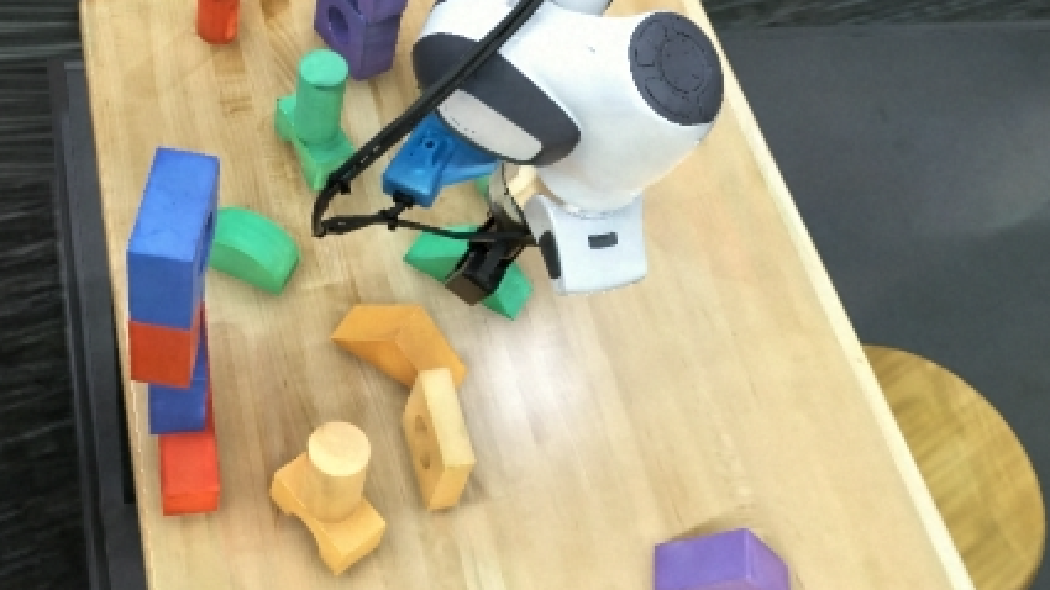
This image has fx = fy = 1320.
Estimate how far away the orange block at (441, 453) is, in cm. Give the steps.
Real span ≈ 10.1 cm
Opposite edges: (419, 373), (455, 503)
Span in pixels = √((455 - 419)² + (503 - 373)²) = 135 px
Distance = focal length × real span / span in pixels = 1320 × 10.1 / 135 = 98.8 cm
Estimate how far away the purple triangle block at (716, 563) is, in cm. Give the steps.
Real span ≈ 9.9 cm
Opposite edges: (655, 555), (787, 574)
Span in pixels = √((787 - 655)² + (574 - 555)²) = 133 px
Distance = focal length × real span / span in pixels = 1320 × 9.9 / 133 = 98.3 cm
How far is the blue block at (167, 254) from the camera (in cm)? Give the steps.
Real span ≈ 10.5 cm
Opposite edges: (152, 325), (191, 150)
Span in pixels = √((191 - 152)² + (325 - 150)²) = 179 px
Distance = focal length × real span / span in pixels = 1320 × 10.5 / 179 = 77.4 cm
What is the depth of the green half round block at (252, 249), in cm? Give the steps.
Real span ≈ 5.1 cm
Opposite edges: (241, 278), (266, 218)
Span in pixels = √((266 - 241)² + (278 - 218)²) = 65 px
Distance = focal length × real span / span in pixels = 1320 × 5.1 / 65 = 103.6 cm
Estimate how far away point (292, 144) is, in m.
1.117
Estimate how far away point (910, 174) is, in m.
2.640
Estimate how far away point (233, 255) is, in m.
1.002
